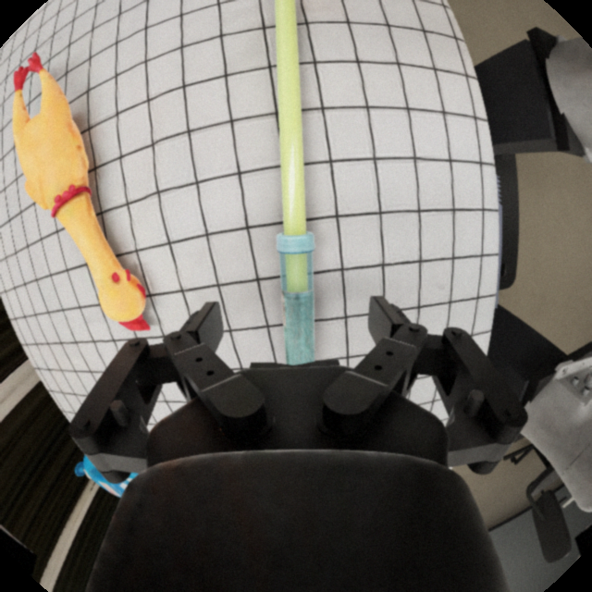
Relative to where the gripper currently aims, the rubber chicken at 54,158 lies 20.7 cm left and 12.3 cm up.
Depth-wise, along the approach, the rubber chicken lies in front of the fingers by 3.2 cm.
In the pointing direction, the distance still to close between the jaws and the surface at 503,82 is 15.7 cm.
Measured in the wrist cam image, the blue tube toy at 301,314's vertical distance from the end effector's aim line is 3.0 cm down.
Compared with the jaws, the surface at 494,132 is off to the right.
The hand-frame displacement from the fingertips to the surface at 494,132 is 30.7 cm right, 19.7 cm up and 20.4 cm forward.
